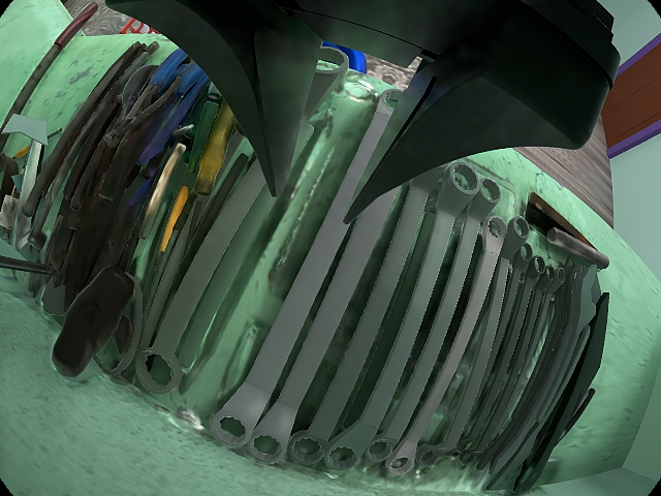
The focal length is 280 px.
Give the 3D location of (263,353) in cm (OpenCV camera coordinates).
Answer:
(-5.1, 8.1, 19.8)

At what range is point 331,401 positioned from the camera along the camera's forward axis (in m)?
0.189

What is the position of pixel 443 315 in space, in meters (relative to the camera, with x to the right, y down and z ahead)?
(0.093, 0.056, 0.210)

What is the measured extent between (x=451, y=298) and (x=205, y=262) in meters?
0.198

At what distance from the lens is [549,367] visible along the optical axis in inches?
8.24

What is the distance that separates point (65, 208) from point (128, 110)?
13.2 centimetres

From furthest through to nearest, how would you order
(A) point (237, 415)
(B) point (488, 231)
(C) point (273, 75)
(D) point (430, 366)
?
1. (B) point (488, 231)
2. (D) point (430, 366)
3. (A) point (237, 415)
4. (C) point (273, 75)

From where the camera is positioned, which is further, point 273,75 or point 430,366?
point 430,366

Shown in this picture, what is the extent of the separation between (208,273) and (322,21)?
17.6 cm

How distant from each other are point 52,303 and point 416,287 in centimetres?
35.1

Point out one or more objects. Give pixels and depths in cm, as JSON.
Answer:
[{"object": "blue pliers", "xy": [149, 117], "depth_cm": 17.0}, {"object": "ring spanner", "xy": [264, 372], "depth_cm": 19.7}]

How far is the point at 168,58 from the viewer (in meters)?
0.200

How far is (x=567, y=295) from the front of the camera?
220 mm

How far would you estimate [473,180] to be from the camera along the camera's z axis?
0.745ft

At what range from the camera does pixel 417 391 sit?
0.196 meters

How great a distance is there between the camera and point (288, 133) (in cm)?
11.1

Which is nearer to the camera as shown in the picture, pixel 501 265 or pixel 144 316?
pixel 144 316

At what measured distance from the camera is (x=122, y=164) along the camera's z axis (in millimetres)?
161
